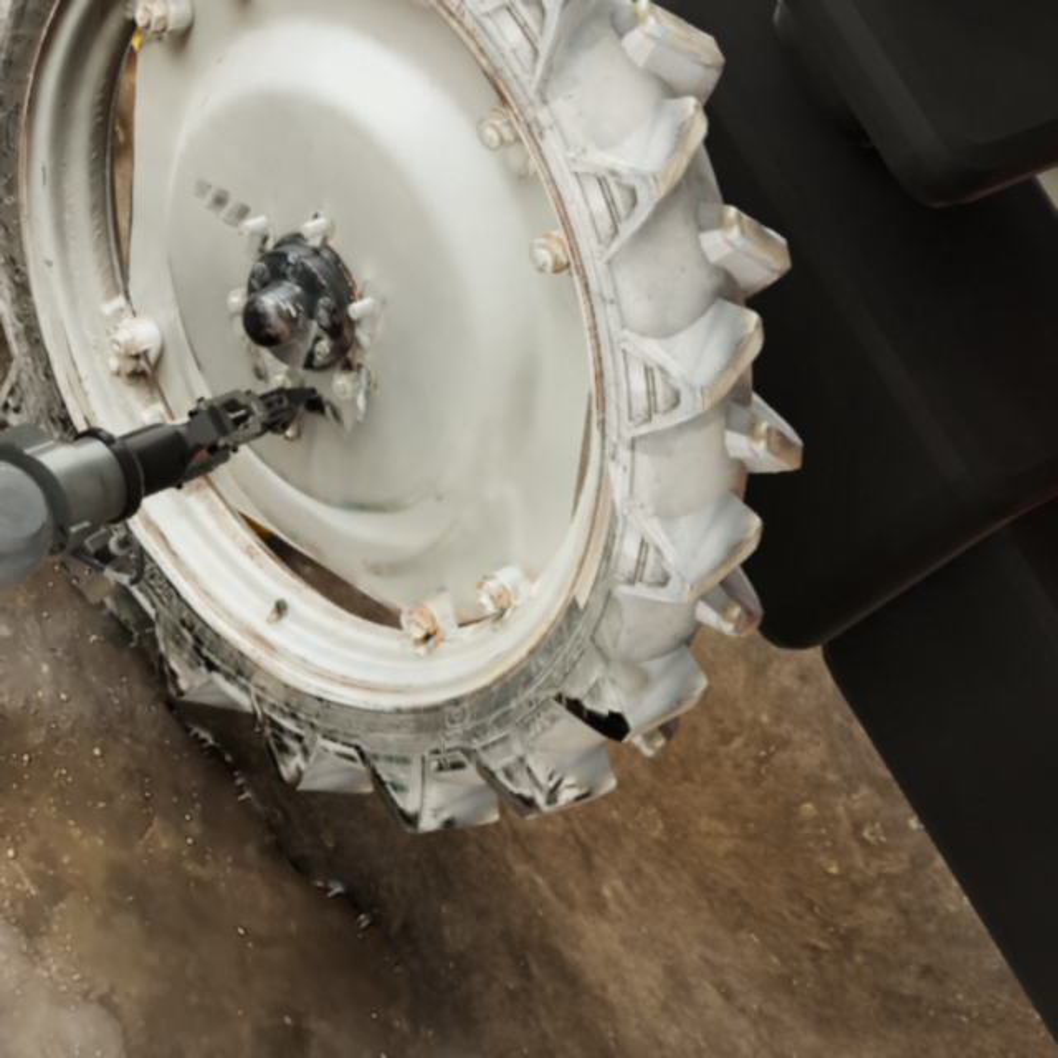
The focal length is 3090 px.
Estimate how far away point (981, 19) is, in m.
2.444
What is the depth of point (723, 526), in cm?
218.5
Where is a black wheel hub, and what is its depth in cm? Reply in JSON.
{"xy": [303, 301], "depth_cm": 238.3}
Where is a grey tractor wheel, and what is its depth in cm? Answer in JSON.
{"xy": [673, 465], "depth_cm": 216.8}
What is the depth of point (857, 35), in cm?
237.4
